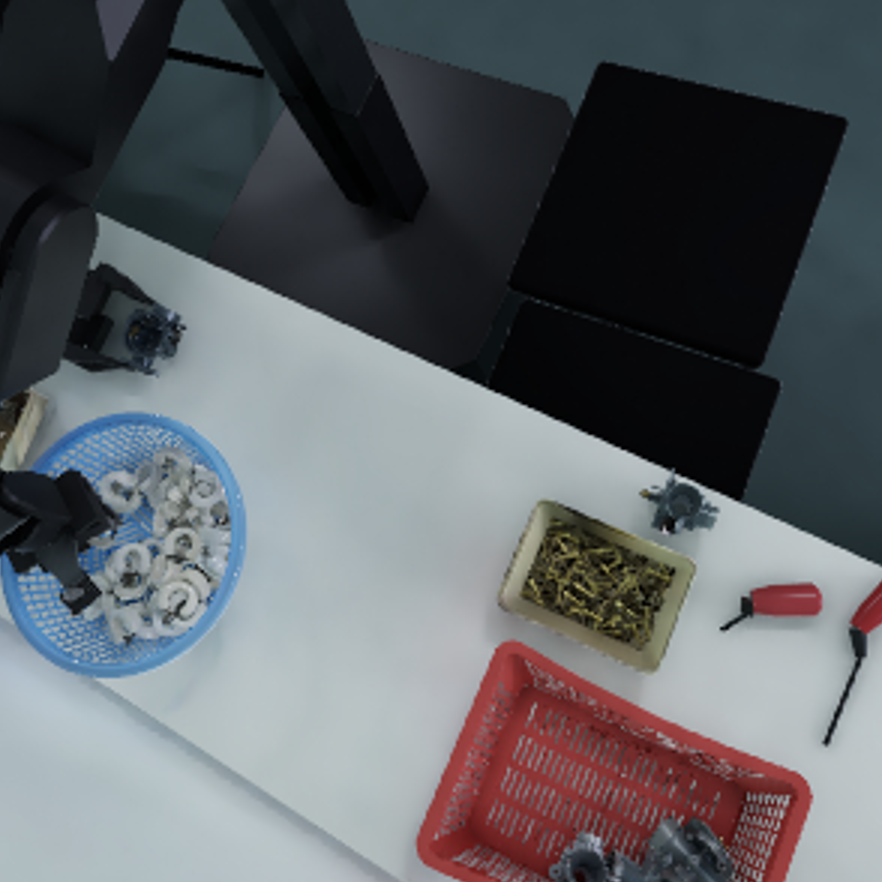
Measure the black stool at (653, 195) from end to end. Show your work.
Real size ~ 41.4 cm
Edges: (555, 163), (803, 246)
Apparent size = sqrt((803 - 555)**2 + (246 - 163)**2) = 262 px
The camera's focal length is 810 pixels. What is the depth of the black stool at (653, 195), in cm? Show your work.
Depth = focal length * real size / apparent size = 810 * 41.4 / 262 = 128.0 cm
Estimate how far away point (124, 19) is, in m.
0.572
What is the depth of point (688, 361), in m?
1.221
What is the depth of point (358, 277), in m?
1.538
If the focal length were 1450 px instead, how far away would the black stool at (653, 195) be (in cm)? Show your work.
Depth = focal length * real size / apparent size = 1450 * 41.4 / 262 = 229.1 cm
